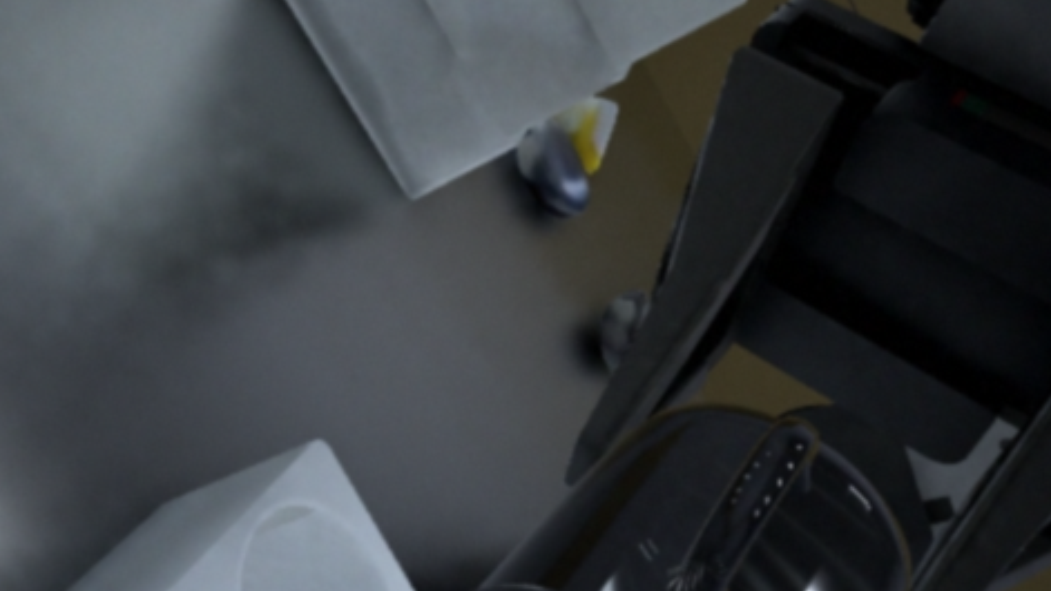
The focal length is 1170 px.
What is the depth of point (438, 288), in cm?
53.7
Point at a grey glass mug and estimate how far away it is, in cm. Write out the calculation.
Position in the image: (788, 545)
Opposite edges: (489, 575), (909, 575)
Size in pixels = 909 - 489 = 420 px
Actual size ≈ 5.9 cm
Distance from the camera = focal length * actual size / size in pixels = 1170 * 5.9 / 420 = 16.4 cm
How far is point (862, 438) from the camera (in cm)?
49.2
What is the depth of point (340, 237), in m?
0.480
